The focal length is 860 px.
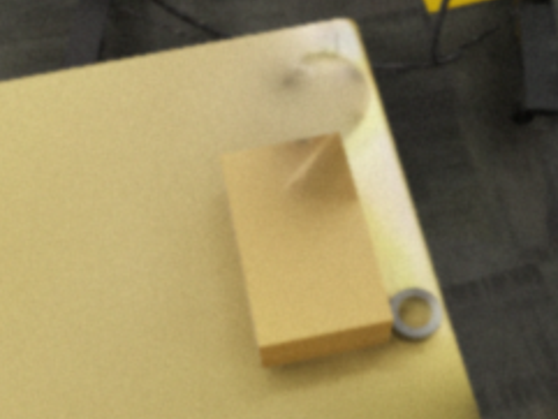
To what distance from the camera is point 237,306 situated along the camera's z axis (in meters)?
0.859

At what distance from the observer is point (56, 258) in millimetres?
891

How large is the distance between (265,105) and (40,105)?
261 mm

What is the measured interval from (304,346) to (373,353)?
0.079 metres

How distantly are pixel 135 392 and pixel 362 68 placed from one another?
44.7 cm

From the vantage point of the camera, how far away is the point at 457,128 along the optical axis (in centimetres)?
173.2

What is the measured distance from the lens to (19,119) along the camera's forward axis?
0.976m

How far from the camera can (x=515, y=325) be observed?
1533mm

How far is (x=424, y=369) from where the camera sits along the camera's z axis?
82.4cm

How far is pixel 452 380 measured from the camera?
0.818 meters

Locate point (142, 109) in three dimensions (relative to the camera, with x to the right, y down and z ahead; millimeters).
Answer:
(-157, -114, 977)

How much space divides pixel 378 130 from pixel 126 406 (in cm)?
40.1

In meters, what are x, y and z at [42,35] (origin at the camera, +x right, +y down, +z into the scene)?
(-0.525, -0.385, 1.882)

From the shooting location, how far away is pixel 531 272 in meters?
1.580
